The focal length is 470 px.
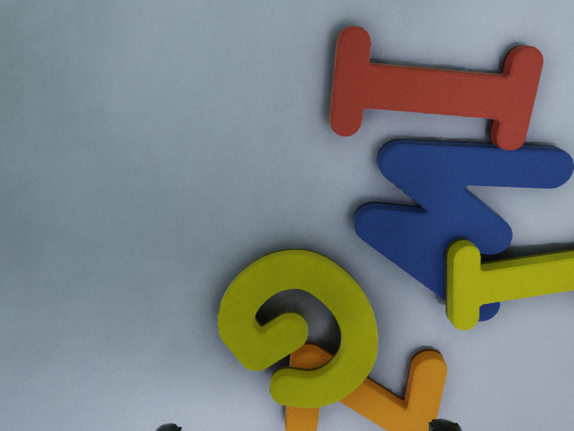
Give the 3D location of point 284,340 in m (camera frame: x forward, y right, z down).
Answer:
(0.122, 0.000, 0.032)

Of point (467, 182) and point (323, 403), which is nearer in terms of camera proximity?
point (467, 182)

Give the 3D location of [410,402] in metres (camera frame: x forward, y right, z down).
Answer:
(0.134, 0.035, 0.052)

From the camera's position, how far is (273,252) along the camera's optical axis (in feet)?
0.392

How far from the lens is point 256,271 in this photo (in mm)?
117

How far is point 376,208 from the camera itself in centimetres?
11.0

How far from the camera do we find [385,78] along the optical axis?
9.7cm

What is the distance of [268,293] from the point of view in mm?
118

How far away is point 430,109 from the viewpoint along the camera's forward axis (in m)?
0.100

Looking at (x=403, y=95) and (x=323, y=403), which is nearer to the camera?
(x=403, y=95)

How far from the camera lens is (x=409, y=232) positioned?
4.41 inches

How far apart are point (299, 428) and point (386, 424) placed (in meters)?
0.025

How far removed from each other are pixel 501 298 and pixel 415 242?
0.025 metres

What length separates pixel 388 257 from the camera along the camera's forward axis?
115 millimetres

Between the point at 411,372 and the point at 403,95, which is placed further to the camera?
the point at 411,372

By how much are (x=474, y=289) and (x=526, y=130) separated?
39mm

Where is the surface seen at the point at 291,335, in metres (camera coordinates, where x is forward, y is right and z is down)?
(0.122, 0.001, 0.030)

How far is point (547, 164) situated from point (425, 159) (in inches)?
1.10

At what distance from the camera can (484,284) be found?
112 mm
